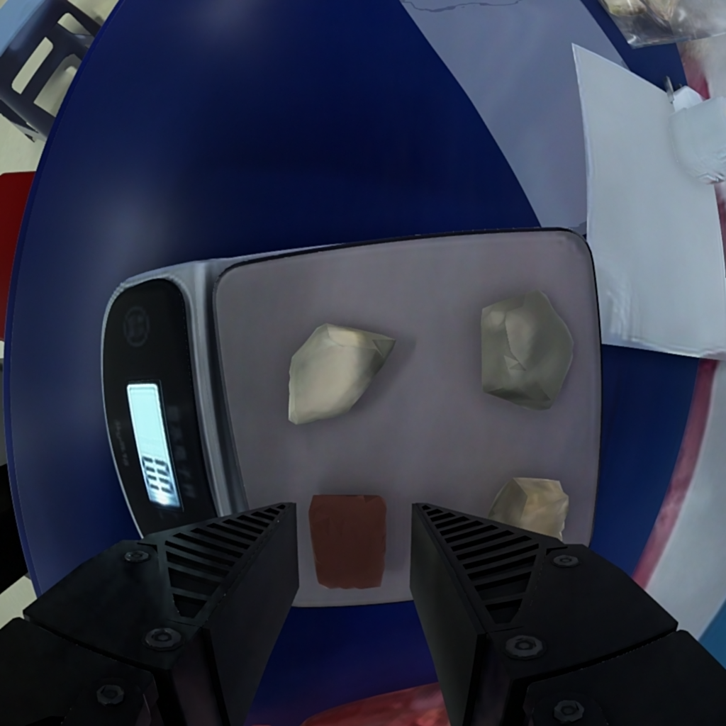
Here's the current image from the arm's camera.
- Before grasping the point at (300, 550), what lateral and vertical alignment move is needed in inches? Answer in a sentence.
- The in-plane displacement between the gripper axis and the point at (300, 550) amounts to 0.7 in left and 0.3 in down.
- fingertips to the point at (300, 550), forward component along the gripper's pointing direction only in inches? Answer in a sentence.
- The fingertips would draw even with the point at (300, 550) after a forward move of 0.7 in.
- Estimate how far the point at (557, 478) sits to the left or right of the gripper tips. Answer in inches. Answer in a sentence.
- In the left-right direction, the point at (557, 478) is displaced from the claw by 2.7 in right.
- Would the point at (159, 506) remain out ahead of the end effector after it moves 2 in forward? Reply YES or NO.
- NO.
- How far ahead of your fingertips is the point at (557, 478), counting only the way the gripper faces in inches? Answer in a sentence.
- To be level with the point at (557, 478), the gripper must still advance 0.5 in.
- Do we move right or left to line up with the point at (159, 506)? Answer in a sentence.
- Horizontally, the point at (159, 506) is offset from the gripper to the left.
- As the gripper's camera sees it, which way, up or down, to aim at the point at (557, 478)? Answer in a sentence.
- For pointing at the point at (557, 478), the required shift in the wrist image is up.
